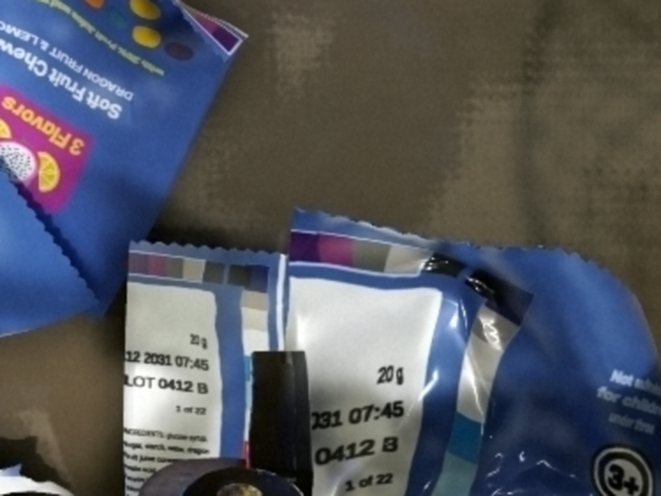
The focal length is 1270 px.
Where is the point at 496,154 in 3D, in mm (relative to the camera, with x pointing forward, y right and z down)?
(273, 35, -20)

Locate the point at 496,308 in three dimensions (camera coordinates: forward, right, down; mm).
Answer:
(167, 22, 8)

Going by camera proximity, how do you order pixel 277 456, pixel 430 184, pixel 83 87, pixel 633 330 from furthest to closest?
pixel 430 184 → pixel 83 87 → pixel 633 330 → pixel 277 456

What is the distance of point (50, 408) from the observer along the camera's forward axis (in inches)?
11.28

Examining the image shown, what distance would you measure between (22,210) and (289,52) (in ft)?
0.210

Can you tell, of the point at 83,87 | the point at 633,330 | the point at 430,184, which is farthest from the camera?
the point at 430,184

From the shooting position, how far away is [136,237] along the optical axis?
270 millimetres

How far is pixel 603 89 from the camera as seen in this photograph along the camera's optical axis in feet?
0.883

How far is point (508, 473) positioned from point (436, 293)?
0.026 m

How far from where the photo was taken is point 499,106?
0.883 ft

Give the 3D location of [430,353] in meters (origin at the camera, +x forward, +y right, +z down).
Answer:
(0.167, 0.013, 0.014)

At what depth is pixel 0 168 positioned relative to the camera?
257mm

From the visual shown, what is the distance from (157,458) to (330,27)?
101 millimetres

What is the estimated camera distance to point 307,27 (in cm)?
26.2

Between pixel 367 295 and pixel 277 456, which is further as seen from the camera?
pixel 367 295

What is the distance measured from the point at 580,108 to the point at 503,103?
1.6cm

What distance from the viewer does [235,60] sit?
0.863 ft

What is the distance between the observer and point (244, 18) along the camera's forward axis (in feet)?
0.854

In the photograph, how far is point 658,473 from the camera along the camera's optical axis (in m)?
0.165

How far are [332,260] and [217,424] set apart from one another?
0.125 metres

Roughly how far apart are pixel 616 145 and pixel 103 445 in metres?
0.133

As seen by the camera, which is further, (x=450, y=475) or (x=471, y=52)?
(x=471, y=52)

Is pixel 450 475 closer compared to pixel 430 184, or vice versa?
pixel 450 475
